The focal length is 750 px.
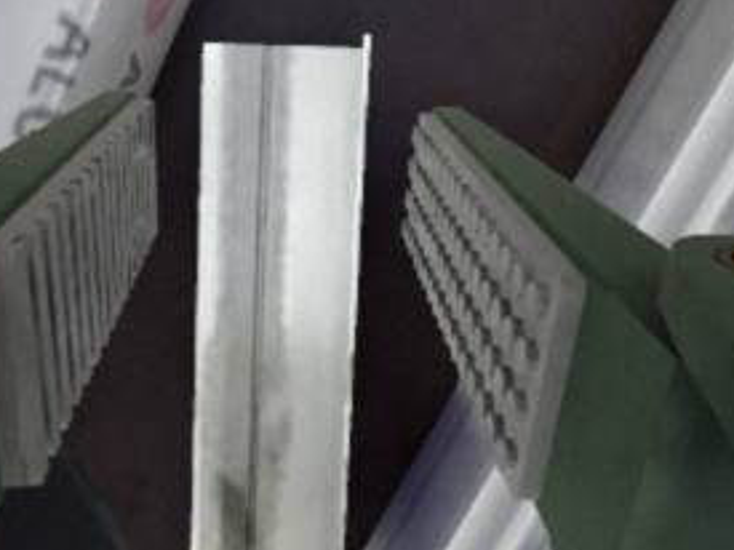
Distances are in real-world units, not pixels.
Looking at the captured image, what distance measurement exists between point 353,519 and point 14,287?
15.6 centimetres

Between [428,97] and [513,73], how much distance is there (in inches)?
0.83

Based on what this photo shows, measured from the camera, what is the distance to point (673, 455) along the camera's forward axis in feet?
0.16

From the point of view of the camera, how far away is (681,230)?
0.14 metres

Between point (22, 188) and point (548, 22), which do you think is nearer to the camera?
point (22, 188)

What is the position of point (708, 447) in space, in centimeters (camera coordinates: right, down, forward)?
(2.1, 1.1, 4.8)

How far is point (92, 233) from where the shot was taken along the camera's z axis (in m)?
0.08

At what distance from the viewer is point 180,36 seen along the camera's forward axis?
0.18 meters

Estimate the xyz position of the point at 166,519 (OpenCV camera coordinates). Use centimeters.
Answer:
(-5.4, 6.5, 19.5)

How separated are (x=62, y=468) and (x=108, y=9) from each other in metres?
0.09

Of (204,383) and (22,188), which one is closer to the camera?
(22,188)

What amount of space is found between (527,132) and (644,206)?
0.06 m

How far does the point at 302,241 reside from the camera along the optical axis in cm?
14.0

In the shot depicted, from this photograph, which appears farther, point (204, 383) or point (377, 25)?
point (377, 25)

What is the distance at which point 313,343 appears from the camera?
14.2 cm

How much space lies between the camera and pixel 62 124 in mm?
91

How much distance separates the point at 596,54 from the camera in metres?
0.19

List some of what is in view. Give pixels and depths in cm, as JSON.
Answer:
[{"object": "profile offcut", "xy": [302, 332], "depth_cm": 14.2}]
